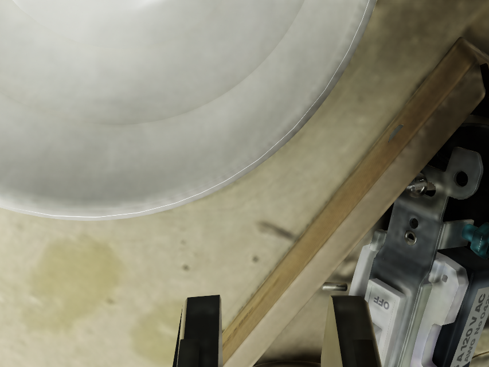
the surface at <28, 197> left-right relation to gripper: Left
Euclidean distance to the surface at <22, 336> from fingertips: 15.6 centimeters
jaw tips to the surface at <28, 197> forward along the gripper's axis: 4.8 centimeters
